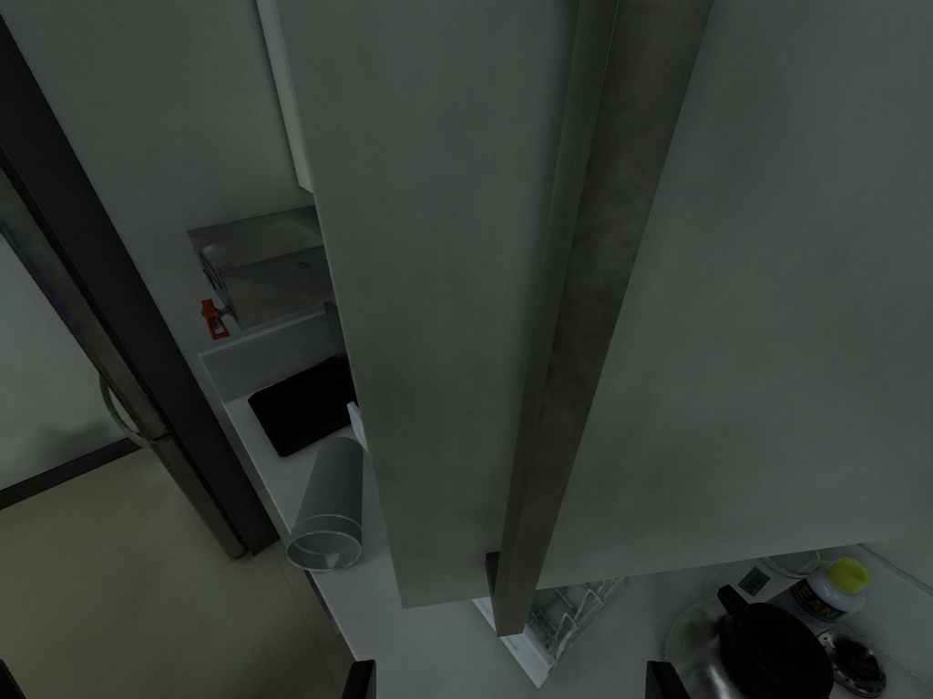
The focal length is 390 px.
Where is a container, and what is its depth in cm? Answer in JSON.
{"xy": [341, 494], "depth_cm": 68.3}
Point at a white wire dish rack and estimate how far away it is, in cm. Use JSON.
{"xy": [532, 648], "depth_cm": 48.4}
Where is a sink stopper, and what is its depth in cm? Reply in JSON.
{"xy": [857, 655], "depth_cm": 57.1}
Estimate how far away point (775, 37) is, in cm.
7.5
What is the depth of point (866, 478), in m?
0.20
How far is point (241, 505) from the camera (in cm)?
132.7
